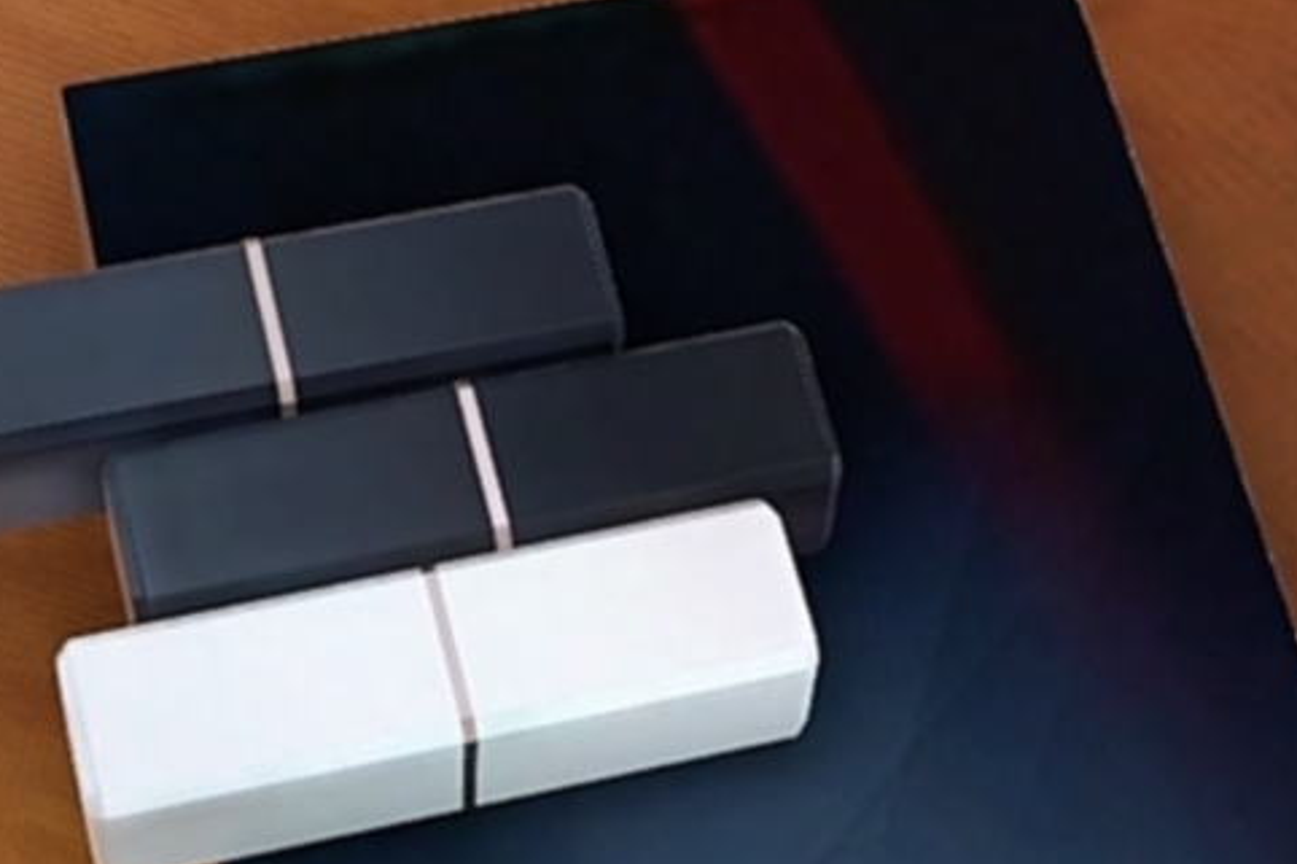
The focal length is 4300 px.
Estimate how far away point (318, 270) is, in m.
0.463
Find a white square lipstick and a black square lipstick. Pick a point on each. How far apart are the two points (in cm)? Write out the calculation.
White square lipstick: at (394, 687), depth ≈ 43.9 cm
Black square lipstick: at (523, 480), depth ≈ 45.3 cm
Difference in the image plane ≈ 2.4 cm
Depth difference = 45.3 - 43.9 = 1.4 cm
Total distance = √(difference in the image plane² + depth difference²) = √(2.4² + 1.4²) = 2.8 cm
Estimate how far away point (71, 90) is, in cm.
49.5
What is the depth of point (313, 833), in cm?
44.7
